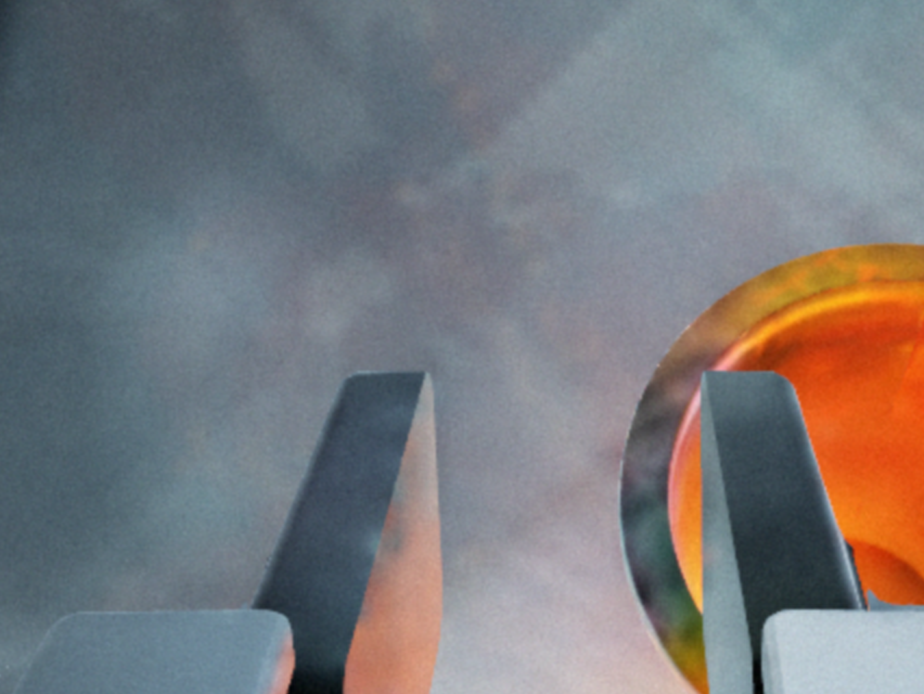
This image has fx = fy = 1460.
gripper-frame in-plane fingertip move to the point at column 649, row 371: Right by 0.8 centimetres, down by 2.9 centimetres.
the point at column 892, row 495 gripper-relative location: Right by 3.6 centimetres, down by 3.2 centimetres, forward by 5.6 centimetres.
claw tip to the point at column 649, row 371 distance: 9.0 centimetres.
